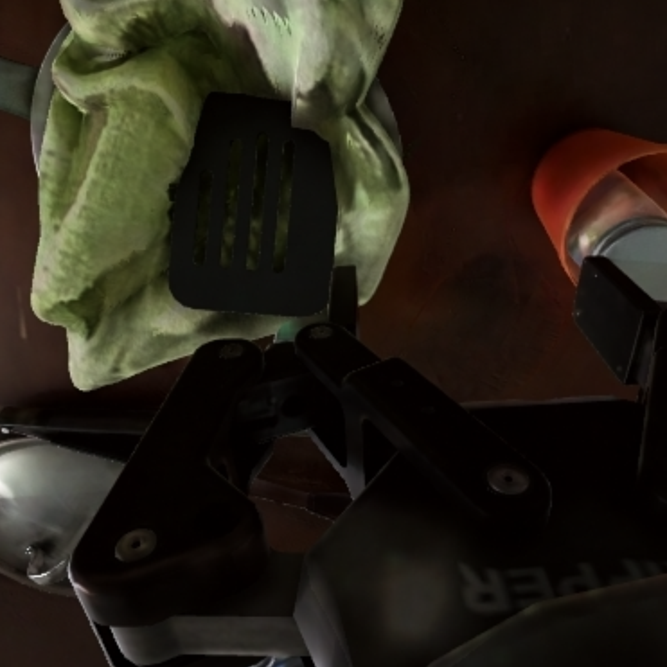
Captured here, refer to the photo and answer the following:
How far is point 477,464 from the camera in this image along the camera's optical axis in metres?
0.075

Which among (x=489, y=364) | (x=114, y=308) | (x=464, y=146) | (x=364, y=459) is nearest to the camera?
(x=364, y=459)

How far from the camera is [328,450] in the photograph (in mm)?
120

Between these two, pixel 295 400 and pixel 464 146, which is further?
pixel 464 146

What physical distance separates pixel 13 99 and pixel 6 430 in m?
0.248

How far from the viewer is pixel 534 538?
0.071m

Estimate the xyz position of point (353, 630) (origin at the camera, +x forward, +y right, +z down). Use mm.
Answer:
(64, 3, 34)

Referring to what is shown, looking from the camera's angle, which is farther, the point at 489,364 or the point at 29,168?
the point at 489,364

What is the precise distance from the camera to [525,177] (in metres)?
0.311

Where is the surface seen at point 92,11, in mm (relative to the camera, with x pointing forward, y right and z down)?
(193, -80, -109)

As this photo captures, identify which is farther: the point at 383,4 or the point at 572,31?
the point at 572,31

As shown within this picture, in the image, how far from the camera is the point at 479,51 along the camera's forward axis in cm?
27.8

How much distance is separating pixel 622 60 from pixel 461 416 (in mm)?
283

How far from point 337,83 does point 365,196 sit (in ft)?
0.152

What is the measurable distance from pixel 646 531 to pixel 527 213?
0.924ft

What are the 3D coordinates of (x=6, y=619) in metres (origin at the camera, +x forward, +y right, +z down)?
(0.555, -0.306, 0.271)

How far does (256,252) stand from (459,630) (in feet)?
0.728

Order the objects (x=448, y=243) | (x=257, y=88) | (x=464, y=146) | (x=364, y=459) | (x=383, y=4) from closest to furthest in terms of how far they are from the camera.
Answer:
(x=364, y=459) < (x=383, y=4) < (x=257, y=88) < (x=464, y=146) < (x=448, y=243)

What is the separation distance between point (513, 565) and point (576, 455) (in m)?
0.024

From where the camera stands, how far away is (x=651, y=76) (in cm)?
27.9

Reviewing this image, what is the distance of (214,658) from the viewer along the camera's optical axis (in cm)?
8.1

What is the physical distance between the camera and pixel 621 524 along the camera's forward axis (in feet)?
0.235

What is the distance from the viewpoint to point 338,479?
445 millimetres
